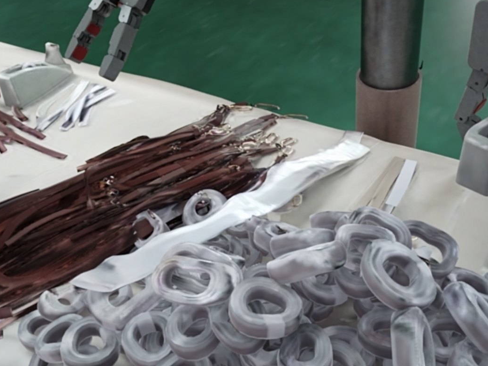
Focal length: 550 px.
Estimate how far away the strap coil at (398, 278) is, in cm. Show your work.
True span ~ 10.1 cm
Endpoints: (366, 248), (428, 305)
Apparent span = sqrt((428 - 366)**2 + (305 - 248)**2) = 84 px
Distance = focal length * true span / apparent span = 550 * 10.1 / 84 = 66.1 cm
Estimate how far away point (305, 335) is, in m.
0.68
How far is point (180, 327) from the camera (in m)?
0.75
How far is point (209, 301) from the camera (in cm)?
68.5
